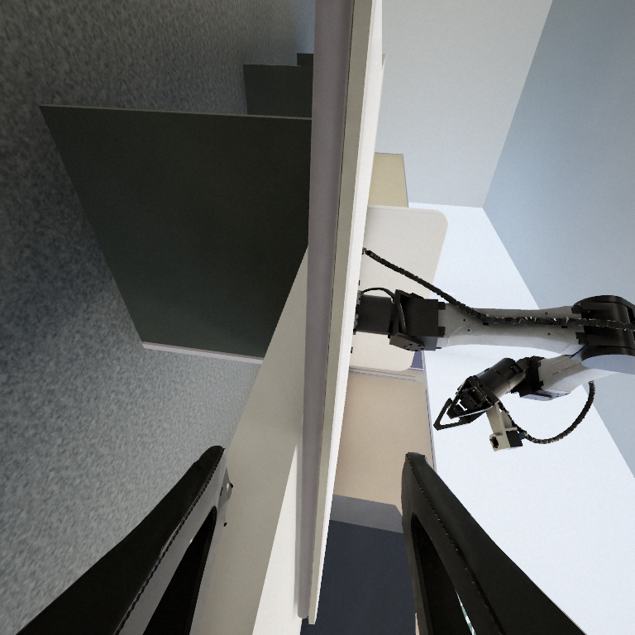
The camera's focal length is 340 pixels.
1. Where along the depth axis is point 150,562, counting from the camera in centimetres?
I'd say 6 centimeters.
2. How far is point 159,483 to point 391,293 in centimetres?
146 centimeters
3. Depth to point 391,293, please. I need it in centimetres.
Approximately 56 centimeters.
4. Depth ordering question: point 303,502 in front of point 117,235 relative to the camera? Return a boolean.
True
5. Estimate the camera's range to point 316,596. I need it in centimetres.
Roughly 20 centimeters from the viewpoint.
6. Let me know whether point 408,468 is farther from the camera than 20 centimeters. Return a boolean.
False
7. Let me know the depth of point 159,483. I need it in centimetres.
Looks like 150 centimeters.
